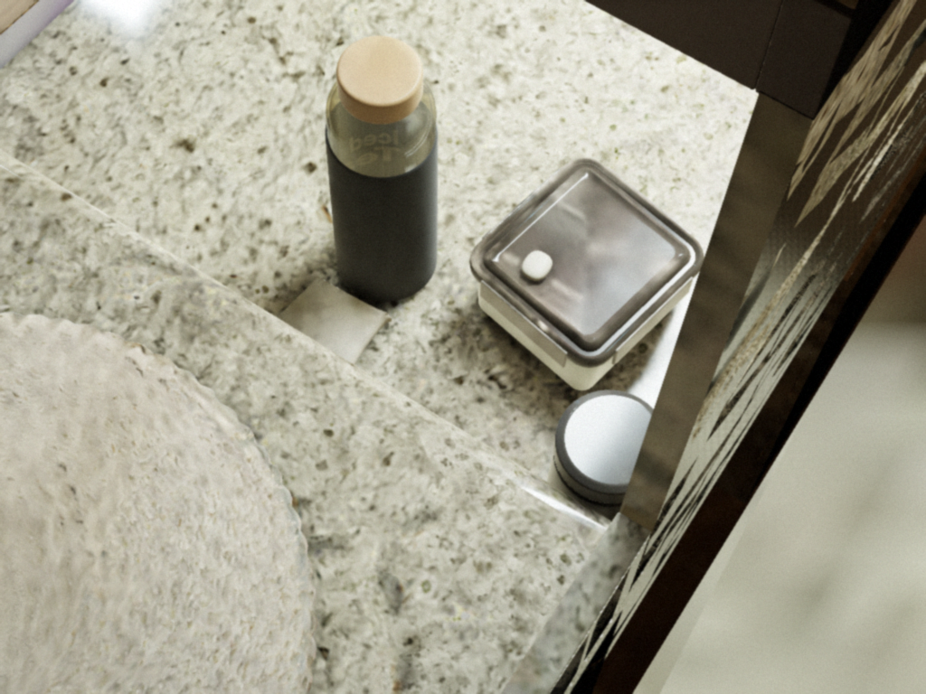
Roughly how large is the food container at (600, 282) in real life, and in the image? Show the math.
Actual size ≈ 12.9 cm
Opposite edges: (513, 336), (650, 200)
Size in pixels = sqrt((650 - 513)^2 + (336 - 200)^2) = 193 px
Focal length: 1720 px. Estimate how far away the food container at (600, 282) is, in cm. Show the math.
Distance from the camera = focal length * actual size / size in pixels = 1720 * 12.9 / 193 = 115.0 cm
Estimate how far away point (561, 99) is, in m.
1.27
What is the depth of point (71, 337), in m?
1.04
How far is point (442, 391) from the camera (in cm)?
116.1
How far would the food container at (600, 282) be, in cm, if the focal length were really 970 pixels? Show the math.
Distance from the camera = focal length * actual size / size in pixels = 970 * 12.9 / 193 = 64.8 cm
